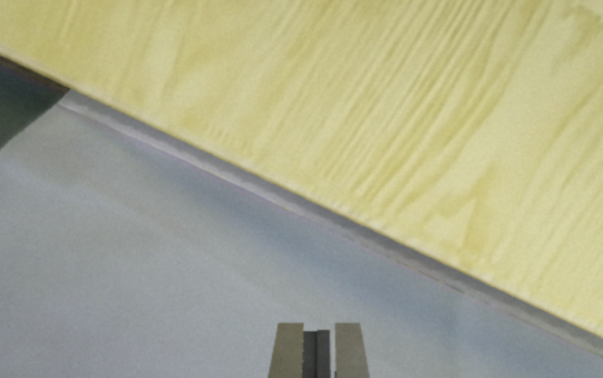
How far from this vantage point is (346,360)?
0.147 m

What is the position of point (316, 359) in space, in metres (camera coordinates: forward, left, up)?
(0.148, -0.002, -0.026)

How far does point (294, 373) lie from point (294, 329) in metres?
0.012

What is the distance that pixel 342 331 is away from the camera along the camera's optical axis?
0.154 metres

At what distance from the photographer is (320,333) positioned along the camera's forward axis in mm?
153

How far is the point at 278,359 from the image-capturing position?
0.147 meters

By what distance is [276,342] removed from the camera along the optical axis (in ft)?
0.496

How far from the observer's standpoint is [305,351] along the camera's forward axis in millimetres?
150

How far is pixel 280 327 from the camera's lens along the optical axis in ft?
0.509

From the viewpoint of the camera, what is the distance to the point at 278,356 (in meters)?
0.148

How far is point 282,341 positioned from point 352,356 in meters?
0.012

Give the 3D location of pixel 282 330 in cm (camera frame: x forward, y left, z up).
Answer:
(15.4, 0.3, -2.2)

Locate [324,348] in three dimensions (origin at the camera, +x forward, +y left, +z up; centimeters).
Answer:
(14.9, -0.4, -2.4)

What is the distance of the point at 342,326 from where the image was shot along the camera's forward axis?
155 mm
